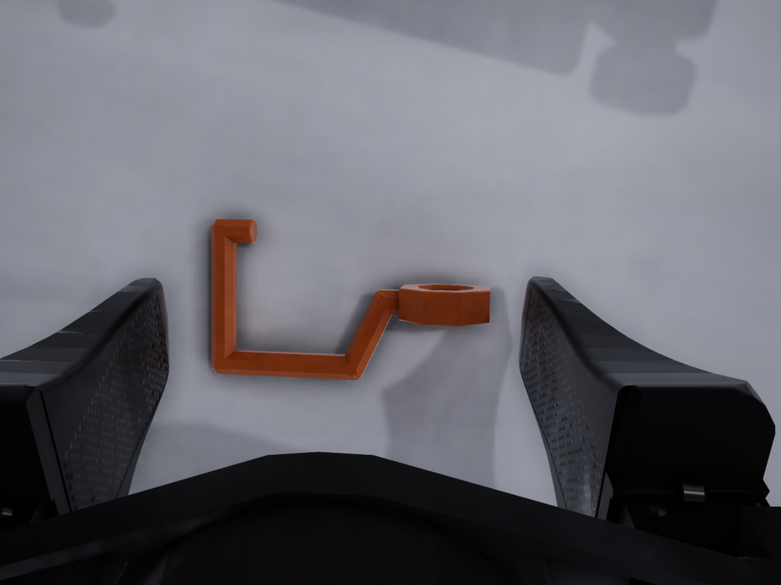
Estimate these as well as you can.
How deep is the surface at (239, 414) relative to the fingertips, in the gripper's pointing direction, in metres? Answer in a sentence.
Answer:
Along the tool axis, the surface at (239, 414) sits beyond the tool tip by 0.005 metres.
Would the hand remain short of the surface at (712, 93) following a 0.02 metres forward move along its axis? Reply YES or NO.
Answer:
YES
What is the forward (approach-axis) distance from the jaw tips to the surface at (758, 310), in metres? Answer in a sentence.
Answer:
Along the tool axis, the surface at (758, 310) sits beyond the tool tip by 0.016 metres.
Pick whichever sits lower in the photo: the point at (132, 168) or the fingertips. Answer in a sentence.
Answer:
In the photo, the fingertips appear lower than the point at (132, 168).
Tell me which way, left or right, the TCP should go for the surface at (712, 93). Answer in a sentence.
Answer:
In the photo, the surface at (712, 93) is found to the right of the gripper.
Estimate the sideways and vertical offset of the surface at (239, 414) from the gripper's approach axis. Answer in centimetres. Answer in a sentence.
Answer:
The alignment correction needed for the surface at (239, 414) in the gripper's own frame is 2.9 centimetres left and 3.3 centimetres down.
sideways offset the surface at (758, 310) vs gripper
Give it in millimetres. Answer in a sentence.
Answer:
The horizontal offset in the image from the tool tip to the surface at (758, 310) is 108 millimetres right.
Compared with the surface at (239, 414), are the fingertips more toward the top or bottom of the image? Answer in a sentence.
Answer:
The fingertips are closer to the top edge than the surface at (239, 414).
